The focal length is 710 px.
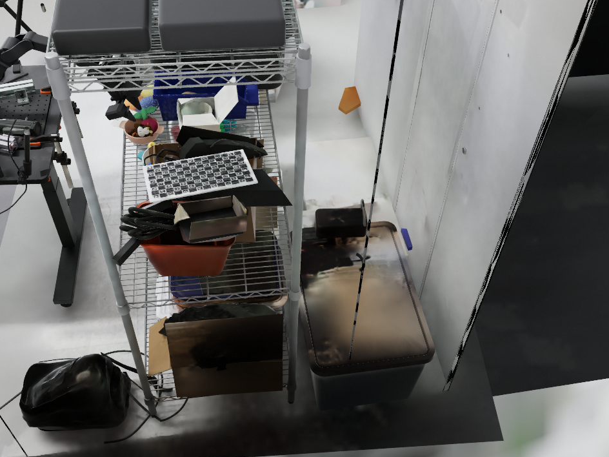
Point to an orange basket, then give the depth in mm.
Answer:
(173,232), 2041 mm

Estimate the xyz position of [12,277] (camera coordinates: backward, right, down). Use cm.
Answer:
(-305.4, -122.0, 20.6)

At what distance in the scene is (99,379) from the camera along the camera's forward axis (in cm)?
241.0

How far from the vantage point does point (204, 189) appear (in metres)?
1.969

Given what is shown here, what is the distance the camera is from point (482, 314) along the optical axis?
300.0 centimetres

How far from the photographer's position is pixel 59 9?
1487mm

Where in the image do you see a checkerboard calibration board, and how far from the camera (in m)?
(222, 170), 2.047 m

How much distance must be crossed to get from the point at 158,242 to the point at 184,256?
19.4 cm

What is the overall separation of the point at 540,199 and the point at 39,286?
2328 mm

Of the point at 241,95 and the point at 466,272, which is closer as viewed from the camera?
the point at 466,272

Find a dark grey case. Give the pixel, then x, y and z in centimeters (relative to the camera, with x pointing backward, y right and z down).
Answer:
(211,10), at (-148.8, -19.3, -45.1)

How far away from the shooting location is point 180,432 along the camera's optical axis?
2635mm

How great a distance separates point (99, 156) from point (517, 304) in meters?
2.093

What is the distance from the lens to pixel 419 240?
2.940 meters

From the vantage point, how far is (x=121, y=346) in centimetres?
285.6

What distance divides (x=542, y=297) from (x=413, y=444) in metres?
0.915

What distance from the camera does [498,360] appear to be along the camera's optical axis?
9.378ft

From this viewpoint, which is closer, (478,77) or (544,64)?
(544,64)

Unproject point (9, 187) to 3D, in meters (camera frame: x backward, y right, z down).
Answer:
(-3.380, -1.366, -0.190)

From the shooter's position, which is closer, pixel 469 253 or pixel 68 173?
pixel 469 253
